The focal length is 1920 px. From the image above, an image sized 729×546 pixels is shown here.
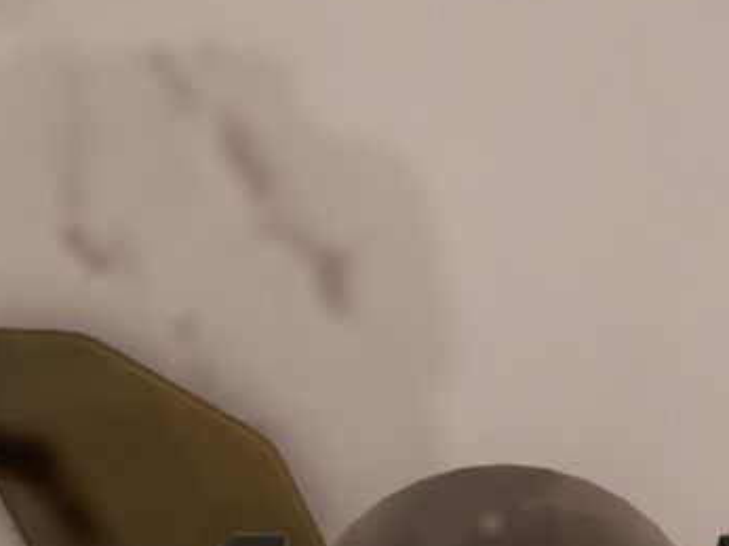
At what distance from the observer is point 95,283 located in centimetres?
16.1

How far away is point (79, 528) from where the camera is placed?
0.16 meters

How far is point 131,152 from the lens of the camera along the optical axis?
15.8cm

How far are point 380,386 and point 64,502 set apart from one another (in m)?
0.03

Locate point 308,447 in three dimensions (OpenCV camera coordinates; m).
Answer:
(-0.005, 0.015, 0.162)

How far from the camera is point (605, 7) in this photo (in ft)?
0.51

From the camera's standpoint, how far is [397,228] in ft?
0.52

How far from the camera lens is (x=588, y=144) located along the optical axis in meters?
0.16

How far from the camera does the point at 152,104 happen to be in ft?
0.52

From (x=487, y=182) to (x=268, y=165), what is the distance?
0.70 inches

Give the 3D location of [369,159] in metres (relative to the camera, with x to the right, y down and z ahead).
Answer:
(0.000, -0.009, 0.157)

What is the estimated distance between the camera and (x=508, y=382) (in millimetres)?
160

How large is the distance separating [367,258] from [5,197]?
0.03m

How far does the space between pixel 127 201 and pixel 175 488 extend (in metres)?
0.02

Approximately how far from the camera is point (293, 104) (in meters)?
0.16

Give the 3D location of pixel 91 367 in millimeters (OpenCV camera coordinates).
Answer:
(-22, 8, 159)
